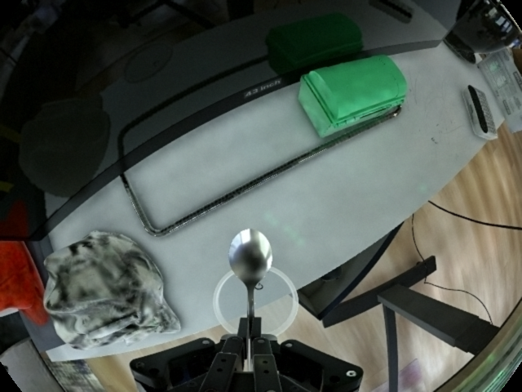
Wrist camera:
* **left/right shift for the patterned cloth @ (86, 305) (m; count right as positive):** -0.198
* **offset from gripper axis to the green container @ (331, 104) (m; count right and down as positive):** 0.091, -0.227
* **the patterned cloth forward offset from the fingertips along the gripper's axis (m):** 0.009
